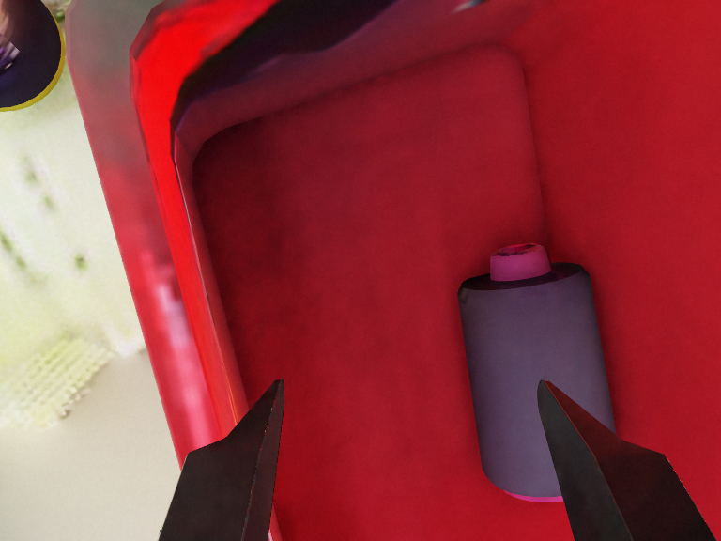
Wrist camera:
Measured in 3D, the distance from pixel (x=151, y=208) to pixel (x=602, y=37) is 213 millimeters.
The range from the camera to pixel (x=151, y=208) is 175 millimeters.
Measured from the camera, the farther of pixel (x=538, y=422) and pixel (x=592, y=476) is pixel (x=538, y=422).
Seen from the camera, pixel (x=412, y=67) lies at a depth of 343 millimeters.
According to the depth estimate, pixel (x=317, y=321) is 343 millimeters from the camera.
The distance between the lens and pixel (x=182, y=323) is 181 millimeters.
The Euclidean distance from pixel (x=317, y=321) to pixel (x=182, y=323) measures 164 millimeters.
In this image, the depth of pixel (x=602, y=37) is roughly 298 millimeters.
